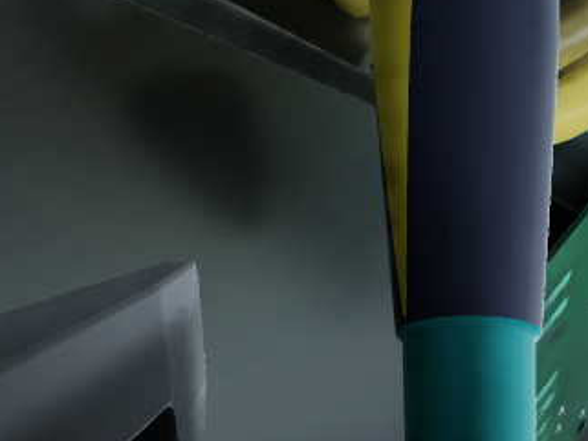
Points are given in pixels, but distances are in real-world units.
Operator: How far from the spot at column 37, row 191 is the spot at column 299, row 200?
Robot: ~0.59m.
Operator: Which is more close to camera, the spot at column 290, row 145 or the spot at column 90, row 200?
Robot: The spot at column 90, row 200.
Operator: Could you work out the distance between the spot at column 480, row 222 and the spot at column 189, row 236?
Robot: ~1.61m.
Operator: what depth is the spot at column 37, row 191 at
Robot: ~1.43m.
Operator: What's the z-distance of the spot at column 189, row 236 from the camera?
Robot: ~1.74m.
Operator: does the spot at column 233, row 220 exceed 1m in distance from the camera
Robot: Yes.
